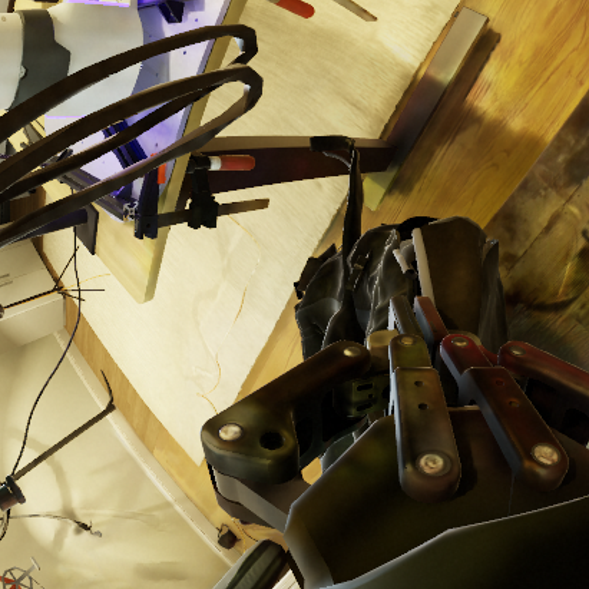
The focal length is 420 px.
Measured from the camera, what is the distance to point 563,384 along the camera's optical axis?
10.2 cm

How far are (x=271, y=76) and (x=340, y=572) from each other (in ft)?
5.249

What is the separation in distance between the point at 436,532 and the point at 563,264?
1.315 ft

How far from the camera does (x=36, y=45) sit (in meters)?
0.317

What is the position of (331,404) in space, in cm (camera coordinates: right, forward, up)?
(1.2, 13.5, -3.6)

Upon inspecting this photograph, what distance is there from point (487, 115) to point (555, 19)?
35.7 centimetres

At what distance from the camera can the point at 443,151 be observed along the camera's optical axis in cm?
113.1

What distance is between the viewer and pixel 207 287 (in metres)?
1.959

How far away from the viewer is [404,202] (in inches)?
49.44

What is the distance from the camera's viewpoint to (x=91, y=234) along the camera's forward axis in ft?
2.152

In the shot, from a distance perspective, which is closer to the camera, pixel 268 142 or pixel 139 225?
pixel 139 225

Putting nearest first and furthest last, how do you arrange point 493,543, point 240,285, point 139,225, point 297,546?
point 493,543 → point 297,546 → point 139,225 → point 240,285

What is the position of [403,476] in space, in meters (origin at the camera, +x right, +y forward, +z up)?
(0.021, 0.074, -0.035)

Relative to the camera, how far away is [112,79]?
407mm

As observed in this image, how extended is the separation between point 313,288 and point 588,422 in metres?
0.440

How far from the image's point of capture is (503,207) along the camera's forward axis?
0.396 metres

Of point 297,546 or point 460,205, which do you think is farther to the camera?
point 460,205

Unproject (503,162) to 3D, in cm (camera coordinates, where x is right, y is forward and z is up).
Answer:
(57.2, 102.9, 37.8)

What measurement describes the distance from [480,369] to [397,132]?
115.1 centimetres

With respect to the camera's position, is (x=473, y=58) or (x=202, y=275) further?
(x=202, y=275)

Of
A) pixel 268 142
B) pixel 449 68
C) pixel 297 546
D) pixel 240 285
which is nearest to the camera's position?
pixel 297 546

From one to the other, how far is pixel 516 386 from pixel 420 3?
4.329ft

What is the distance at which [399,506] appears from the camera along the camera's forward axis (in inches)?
2.81
